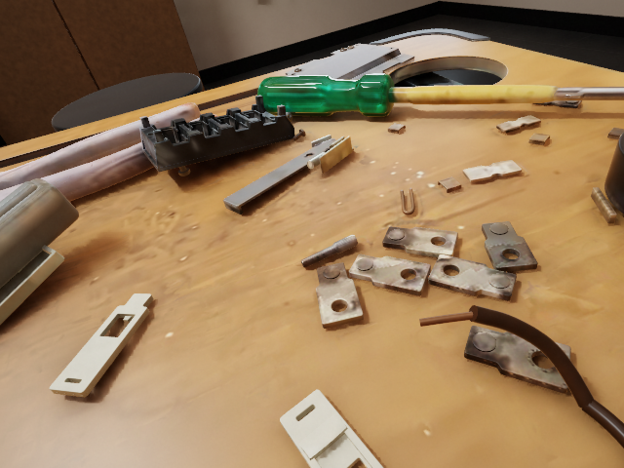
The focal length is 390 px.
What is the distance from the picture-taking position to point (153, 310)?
0.141 m

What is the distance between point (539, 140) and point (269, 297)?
142 mm

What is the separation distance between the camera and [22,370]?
0.131 metres

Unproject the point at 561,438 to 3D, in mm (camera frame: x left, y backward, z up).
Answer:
(-55, -84, -45)

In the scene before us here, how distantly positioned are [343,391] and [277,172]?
11.9 centimetres

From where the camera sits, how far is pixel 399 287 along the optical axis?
12.4cm

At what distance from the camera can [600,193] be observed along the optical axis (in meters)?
0.138

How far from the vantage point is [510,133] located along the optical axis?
0.632 feet

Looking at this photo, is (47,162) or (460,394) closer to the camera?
(460,394)

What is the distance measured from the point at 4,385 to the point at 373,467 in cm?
11.8

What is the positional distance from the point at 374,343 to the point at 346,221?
6.0 centimetres

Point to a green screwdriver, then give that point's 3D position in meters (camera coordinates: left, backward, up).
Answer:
(379, 98), at (-0.038, -0.220, 0.076)

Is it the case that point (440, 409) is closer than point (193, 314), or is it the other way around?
point (440, 409)

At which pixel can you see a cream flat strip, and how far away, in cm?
(96, 360), 12.2 cm

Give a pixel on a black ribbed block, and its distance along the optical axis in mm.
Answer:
(203, 138), 205 mm

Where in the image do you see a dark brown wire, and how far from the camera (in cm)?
[587,405], 8.5 cm

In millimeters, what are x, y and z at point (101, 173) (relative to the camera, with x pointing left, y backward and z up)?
(113, -217, 33)

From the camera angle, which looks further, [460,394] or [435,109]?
[435,109]

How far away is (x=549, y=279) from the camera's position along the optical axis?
0.118m

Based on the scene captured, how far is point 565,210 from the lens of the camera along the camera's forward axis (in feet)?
0.464

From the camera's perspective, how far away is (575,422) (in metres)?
0.086
